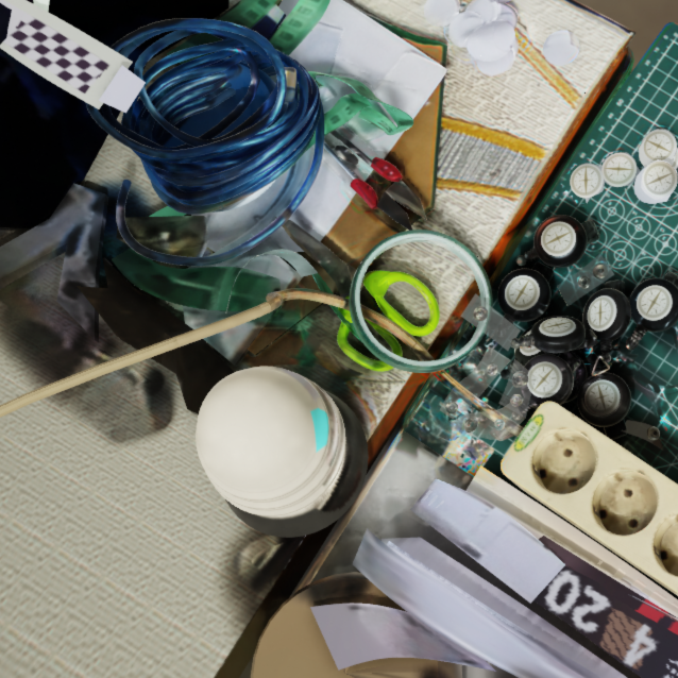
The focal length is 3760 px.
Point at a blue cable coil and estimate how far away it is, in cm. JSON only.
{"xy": [191, 152], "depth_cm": 229.4}
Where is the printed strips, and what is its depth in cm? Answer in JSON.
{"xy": [514, 523], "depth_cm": 221.4}
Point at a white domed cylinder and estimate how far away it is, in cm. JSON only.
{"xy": [292, 482], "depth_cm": 218.1}
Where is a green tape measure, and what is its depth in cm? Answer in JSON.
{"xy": [308, 2], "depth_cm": 235.6}
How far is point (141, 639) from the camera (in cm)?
226.7
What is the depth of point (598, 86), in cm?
230.2
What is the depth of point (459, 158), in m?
2.309
